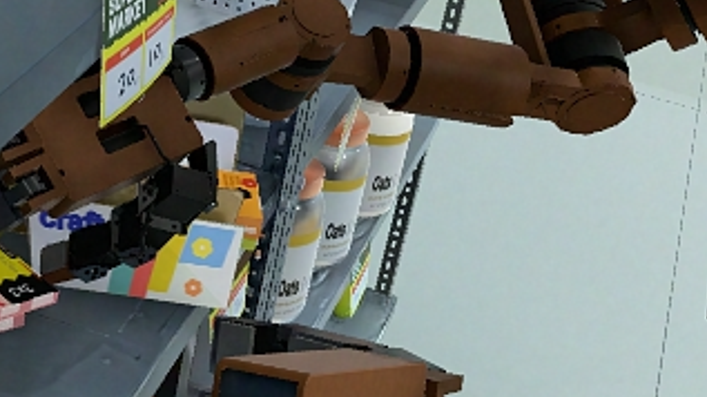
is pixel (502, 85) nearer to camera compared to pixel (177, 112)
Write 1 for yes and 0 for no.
0
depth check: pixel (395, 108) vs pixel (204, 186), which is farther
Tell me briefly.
pixel (395, 108)
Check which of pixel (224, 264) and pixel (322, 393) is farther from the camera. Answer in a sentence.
Pixel (224, 264) is deeper.
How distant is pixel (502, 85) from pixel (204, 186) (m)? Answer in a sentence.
I'd say 0.33 m.
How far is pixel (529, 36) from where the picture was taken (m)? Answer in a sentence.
Pixel (529, 36) sits about 1.40 m away.
